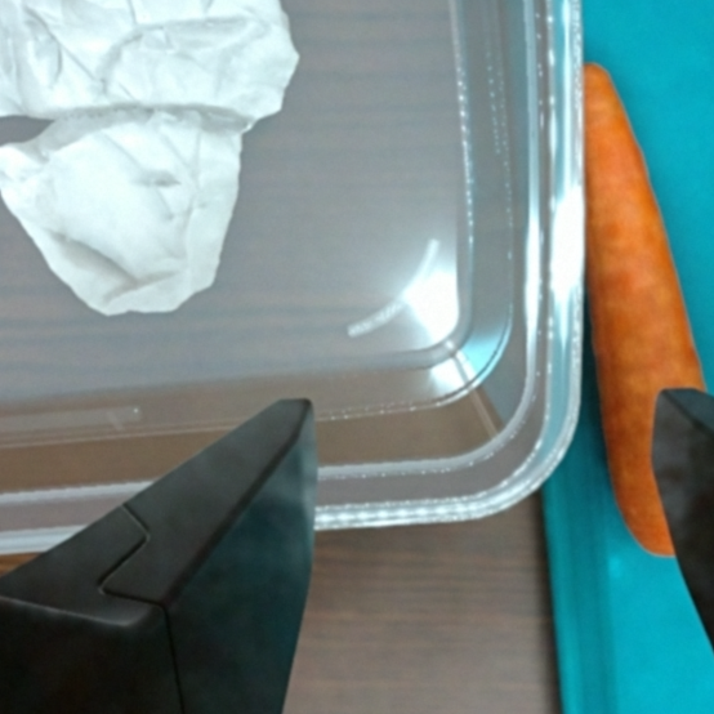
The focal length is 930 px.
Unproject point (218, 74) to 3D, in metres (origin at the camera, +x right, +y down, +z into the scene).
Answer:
(-0.033, -0.068, 0.227)

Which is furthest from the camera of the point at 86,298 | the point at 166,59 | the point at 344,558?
the point at 344,558

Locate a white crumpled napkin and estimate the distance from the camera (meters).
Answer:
(177, 58), 0.221 meters

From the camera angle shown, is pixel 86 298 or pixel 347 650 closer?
pixel 86 298

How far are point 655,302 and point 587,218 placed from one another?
0.092 ft

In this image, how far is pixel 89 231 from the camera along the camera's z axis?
24.5 centimetres

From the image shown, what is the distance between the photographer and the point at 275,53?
0.23m

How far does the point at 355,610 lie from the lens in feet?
0.92

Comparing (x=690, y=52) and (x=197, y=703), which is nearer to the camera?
(x=197, y=703)

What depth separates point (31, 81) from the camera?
9.17 inches

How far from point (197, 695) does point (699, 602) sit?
55mm

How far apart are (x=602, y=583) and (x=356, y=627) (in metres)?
0.07

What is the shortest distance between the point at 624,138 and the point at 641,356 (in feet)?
0.18

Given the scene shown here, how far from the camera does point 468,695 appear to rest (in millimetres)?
281

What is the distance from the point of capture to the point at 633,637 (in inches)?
10.58

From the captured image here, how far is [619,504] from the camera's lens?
24.7cm

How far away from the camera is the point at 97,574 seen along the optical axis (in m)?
0.07

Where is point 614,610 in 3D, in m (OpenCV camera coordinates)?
(0.075, 0.074, 0.268)
